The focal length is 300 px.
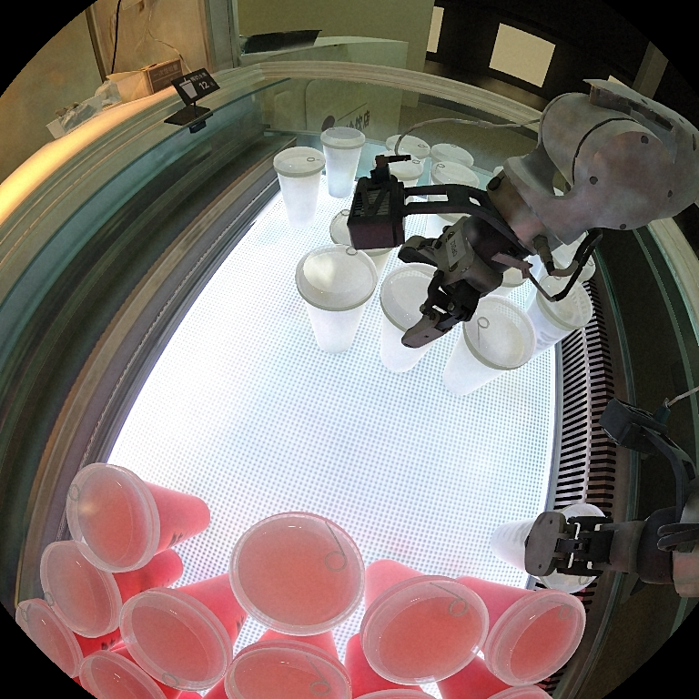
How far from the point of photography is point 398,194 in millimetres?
198

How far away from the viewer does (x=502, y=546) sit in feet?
0.870

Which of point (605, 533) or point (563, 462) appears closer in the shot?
point (605, 533)

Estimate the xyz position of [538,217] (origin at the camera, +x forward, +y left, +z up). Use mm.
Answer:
(159, -128, 89)

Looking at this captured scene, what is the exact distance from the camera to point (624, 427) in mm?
150

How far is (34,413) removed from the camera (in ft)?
0.812

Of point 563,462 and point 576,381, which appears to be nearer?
point 563,462

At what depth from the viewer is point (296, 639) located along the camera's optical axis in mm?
145

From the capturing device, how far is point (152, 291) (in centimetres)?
37.2

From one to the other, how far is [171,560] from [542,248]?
1.604 ft

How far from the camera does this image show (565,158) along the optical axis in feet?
0.419

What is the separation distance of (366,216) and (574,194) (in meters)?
0.139

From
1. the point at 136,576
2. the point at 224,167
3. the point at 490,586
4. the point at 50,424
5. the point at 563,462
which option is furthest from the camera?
the point at 224,167

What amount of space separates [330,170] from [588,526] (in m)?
0.690

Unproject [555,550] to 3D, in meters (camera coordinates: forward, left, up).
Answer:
(0.156, -0.163, -0.159)

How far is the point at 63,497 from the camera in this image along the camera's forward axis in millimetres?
240

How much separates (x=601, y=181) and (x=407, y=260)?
0.235 m
